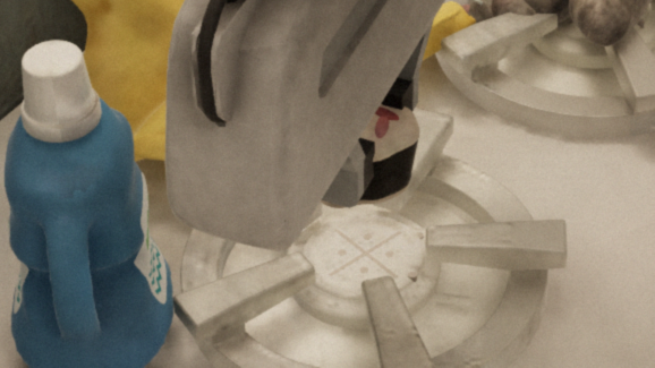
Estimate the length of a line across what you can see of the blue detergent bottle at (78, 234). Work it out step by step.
Physical size ≈ 4.5 cm
Edge pixels: (9, 237), (149, 231)
Size in pixels = √((149 − 9)² + (237 − 231)²) = 140 px
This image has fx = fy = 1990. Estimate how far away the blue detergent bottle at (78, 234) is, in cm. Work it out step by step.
Distance from the camera = focal length × physical size ÷ size in pixels = 1990 × 4.5 ÷ 140 = 64.0 cm
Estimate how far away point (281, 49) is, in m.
0.509
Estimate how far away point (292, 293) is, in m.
0.680
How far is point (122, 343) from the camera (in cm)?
64.4
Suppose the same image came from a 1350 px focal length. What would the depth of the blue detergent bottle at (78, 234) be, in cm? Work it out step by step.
Distance from the camera = focal length × physical size ÷ size in pixels = 1350 × 4.5 ÷ 140 = 43.4 cm
